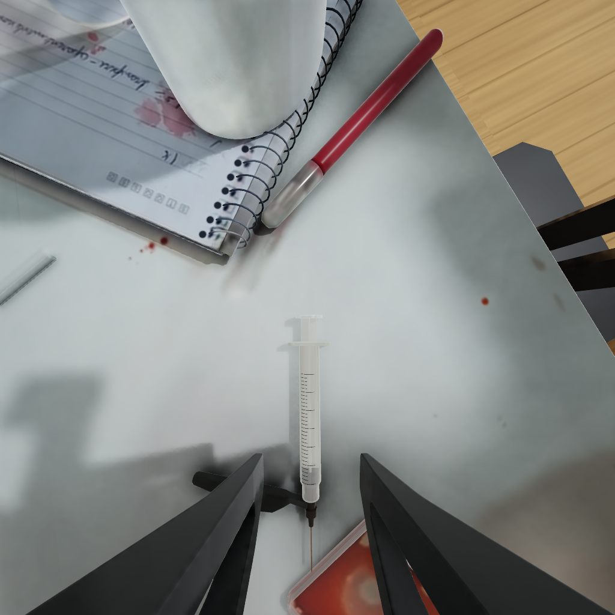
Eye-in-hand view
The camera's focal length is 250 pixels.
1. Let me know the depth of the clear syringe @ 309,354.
Roughly 122 mm
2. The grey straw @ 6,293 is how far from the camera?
Roughly 131 mm
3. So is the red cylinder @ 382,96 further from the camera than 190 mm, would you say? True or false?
False
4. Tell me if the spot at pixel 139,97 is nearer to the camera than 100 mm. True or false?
False
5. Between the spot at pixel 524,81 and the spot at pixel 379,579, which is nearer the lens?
The spot at pixel 379,579
